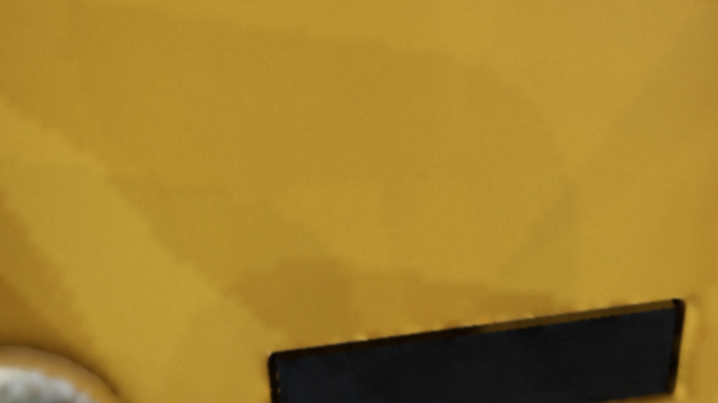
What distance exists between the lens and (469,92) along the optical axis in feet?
0.097

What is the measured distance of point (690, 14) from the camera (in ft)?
0.097

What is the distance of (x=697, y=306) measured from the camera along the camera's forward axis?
0.113 ft

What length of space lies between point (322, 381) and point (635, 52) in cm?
1.5

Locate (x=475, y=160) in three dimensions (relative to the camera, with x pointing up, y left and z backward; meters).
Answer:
(0.001, -0.004, -0.031)

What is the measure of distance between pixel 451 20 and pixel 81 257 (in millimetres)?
14

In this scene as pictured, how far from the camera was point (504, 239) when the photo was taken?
32 mm

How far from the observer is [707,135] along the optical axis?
0.031 metres

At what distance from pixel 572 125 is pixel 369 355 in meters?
0.010

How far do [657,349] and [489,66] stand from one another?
0.043 ft

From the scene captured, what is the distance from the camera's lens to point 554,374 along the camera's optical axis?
35 mm

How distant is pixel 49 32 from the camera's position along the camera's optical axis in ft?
0.089

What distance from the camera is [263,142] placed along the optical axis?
1.16 inches

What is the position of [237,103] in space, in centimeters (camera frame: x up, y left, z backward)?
(0.3, 0.4, -2.9)

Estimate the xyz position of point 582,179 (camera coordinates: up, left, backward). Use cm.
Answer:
(0.1, -0.7, -3.1)

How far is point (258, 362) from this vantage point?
0.033 m
